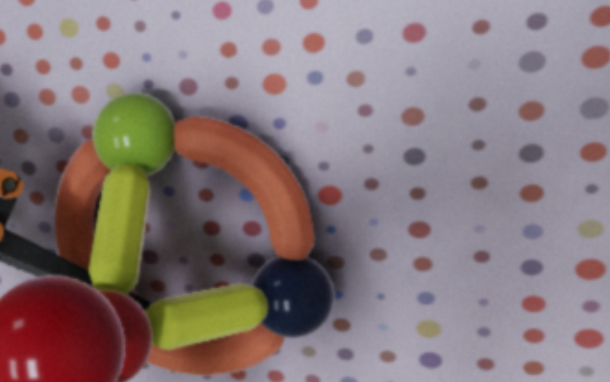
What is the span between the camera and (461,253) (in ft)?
1.029

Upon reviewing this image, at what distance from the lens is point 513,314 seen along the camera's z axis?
0.319 m

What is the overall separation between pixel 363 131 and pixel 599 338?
123 millimetres

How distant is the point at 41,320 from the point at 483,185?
195 mm

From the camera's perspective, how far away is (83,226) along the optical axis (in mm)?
324

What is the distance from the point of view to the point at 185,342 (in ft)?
0.886

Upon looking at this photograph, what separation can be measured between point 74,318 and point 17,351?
0.047 feet

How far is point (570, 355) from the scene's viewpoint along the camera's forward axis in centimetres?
32.1

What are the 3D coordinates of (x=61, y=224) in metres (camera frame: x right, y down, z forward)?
(-0.110, 0.015, 0.322)

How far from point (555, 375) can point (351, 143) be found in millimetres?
128

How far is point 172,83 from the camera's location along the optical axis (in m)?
0.310

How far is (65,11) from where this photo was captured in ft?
1.008

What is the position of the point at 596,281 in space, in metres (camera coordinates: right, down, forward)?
(0.108, 0.035, 0.308)

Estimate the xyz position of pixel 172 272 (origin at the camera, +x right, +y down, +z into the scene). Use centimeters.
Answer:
(-6.2, 3.8, 34.3)

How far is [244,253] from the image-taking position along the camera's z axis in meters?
0.332

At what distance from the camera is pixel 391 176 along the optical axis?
30.7 centimetres
